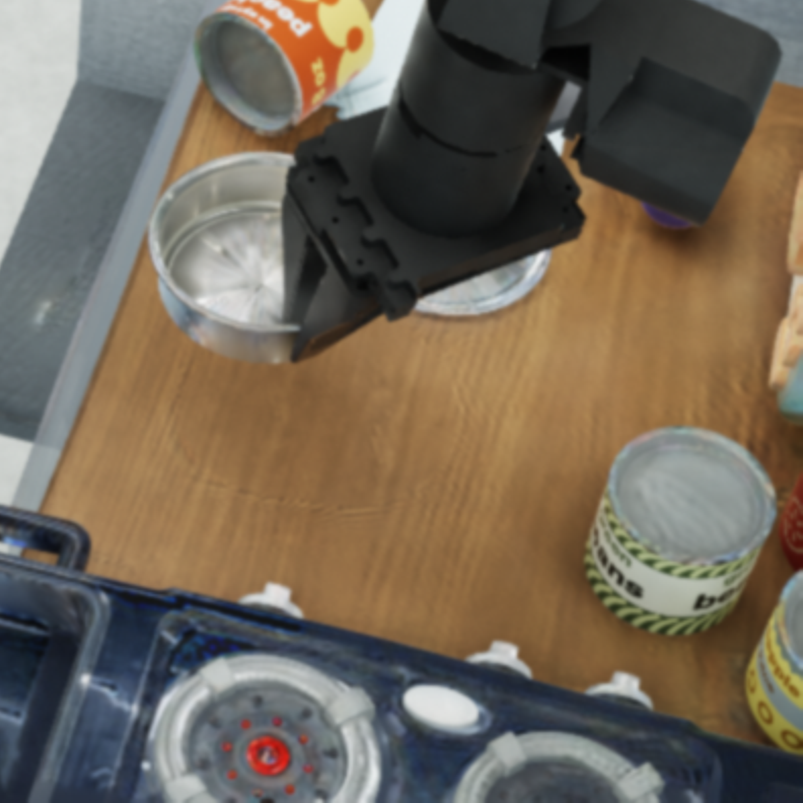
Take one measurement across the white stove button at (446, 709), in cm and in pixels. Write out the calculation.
Actual span ≈ 2.9 cm
Endpoints: (403, 698), (478, 717)
Span in the image = √((478 - 403)² + (717 - 698)²) = 77 px
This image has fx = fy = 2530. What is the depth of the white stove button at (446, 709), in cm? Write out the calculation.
Depth = focal length · actual span / span in the image = 2530 · 2.9 / 77 = 95.3 cm
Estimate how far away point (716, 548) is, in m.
1.018
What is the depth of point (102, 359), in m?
1.121
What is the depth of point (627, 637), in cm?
104.9
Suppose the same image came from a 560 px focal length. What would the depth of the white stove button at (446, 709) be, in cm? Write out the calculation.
Depth = focal length · actual span / span in the image = 560 · 2.9 / 77 = 21.1 cm
